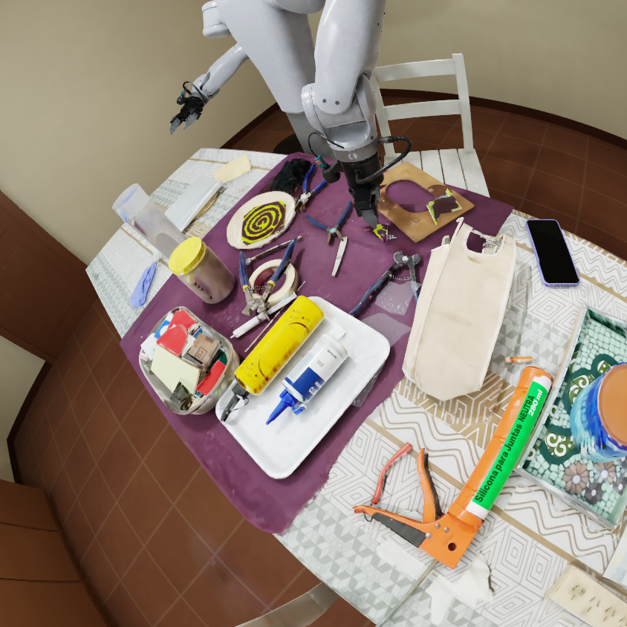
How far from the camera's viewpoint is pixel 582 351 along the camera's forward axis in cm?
38.8

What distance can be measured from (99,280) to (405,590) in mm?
1278

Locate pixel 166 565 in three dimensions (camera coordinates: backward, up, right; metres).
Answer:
(-1.102, -1.191, -0.710)

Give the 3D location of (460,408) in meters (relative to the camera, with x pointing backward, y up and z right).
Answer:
(-0.431, -0.139, 0.218)

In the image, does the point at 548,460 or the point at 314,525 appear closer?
the point at 548,460

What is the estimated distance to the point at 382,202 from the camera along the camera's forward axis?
693 millimetres

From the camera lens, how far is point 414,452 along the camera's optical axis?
42.4 centimetres

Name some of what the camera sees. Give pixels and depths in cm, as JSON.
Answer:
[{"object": "beige canvas bag", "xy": [441, 359], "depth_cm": 41.2}, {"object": "yellow bottle", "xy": [260, 372], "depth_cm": 51.6}, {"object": "black phone", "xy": [544, 241], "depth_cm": 50.0}, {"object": "wheeled tile nippers", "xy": [400, 258], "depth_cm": 58.2}, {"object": "brown board", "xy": [387, 207], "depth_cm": 67.9}, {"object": "flat silvery-grey rectangle", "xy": [196, 199], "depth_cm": 98.0}]

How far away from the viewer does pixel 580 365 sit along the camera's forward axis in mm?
380

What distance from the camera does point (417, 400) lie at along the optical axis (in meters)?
0.462

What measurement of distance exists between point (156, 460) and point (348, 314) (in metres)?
1.441

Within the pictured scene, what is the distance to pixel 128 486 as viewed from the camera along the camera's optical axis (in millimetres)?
1392

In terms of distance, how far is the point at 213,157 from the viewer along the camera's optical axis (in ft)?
3.870

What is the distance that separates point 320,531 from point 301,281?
46.4 cm

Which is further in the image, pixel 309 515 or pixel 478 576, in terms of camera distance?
pixel 309 515

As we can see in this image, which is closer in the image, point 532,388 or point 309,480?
point 532,388

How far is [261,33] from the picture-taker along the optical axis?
594mm

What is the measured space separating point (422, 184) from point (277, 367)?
520 millimetres
